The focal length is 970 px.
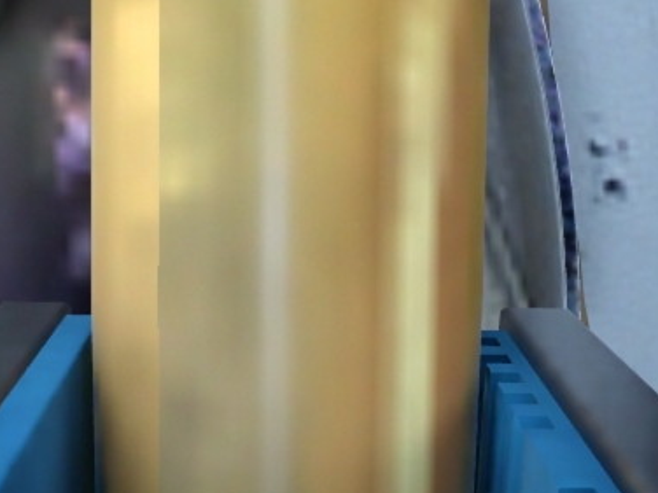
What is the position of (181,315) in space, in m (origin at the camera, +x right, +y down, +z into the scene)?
(-0.010, 0.004, 0.062)

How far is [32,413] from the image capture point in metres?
0.060

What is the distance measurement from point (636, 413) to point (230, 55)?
1.33 inches

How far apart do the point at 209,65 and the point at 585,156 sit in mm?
147

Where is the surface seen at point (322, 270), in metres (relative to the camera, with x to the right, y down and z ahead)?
(0.000, 0.002, 0.061)

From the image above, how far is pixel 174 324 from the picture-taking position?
63mm

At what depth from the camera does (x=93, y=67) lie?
0.235 ft

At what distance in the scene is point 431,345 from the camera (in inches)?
2.55

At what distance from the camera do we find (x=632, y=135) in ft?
0.656

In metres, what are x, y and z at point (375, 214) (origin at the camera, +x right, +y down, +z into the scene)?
(0.003, -0.002, 0.062)

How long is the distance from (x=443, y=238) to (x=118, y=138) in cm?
2.3

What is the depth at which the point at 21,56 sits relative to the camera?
0.119 m

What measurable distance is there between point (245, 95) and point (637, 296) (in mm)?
152

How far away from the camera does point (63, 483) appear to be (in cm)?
6.6

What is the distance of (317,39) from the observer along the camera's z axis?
0.202 feet

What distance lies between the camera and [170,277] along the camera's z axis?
0.063 meters

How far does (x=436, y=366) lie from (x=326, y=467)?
0.41 inches
